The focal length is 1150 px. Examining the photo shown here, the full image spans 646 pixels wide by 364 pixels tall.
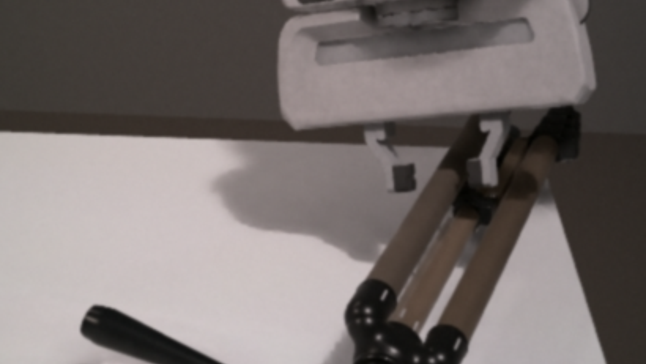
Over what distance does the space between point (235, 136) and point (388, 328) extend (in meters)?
2.068

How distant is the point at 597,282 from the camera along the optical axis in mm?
2089

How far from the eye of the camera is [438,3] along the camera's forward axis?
0.696 m

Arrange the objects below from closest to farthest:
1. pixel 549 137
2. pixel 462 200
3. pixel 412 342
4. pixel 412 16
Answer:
pixel 412 342 < pixel 412 16 < pixel 462 200 < pixel 549 137

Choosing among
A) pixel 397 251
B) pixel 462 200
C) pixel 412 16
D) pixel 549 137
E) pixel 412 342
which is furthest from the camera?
pixel 549 137

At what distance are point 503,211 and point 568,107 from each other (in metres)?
0.186

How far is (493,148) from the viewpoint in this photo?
70.9 cm

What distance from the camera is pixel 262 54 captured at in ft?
8.765

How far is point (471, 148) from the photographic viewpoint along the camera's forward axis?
78.1 cm

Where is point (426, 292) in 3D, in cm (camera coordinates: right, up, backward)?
(5.9, -6.3, -66.2)

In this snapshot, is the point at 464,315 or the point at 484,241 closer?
the point at 464,315

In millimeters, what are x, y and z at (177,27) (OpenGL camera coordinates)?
(-334, 354, -2653)

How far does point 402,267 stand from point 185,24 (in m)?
2.078

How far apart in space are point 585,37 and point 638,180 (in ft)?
6.128

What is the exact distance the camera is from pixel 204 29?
8.699ft

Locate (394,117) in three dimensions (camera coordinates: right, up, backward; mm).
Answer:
(45, 41, -724)

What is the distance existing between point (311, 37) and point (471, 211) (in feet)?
0.505

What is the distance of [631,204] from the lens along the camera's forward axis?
238.0 centimetres

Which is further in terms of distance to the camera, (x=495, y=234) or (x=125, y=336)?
(x=495, y=234)

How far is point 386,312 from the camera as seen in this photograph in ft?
2.004

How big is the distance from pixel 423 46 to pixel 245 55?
1.987 meters

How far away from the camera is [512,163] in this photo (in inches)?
31.94

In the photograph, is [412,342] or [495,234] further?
[495,234]
